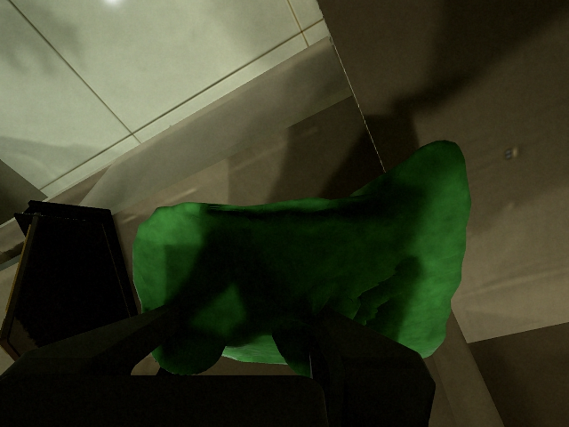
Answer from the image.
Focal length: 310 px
Which object has the greater depth, the green cloth @ (326, 253) or the point at (436, 379)? point at (436, 379)
Which object has the greater depth, the point at (568, 294) or the point at (383, 290)? point at (568, 294)
Which object has the greater depth, the point at (121, 101) or the point at (253, 98)? point at (121, 101)
Which object has the greater depth, the point at (237, 174) or the point at (144, 323)? point at (237, 174)
How far would I have to move to get from the point at (121, 101) to the green cloth @ (326, 253) in a straight line in inches? 40.2
Tell me the distance between the point at (144, 323) and the point at (253, 98). In inches, please. 11.3
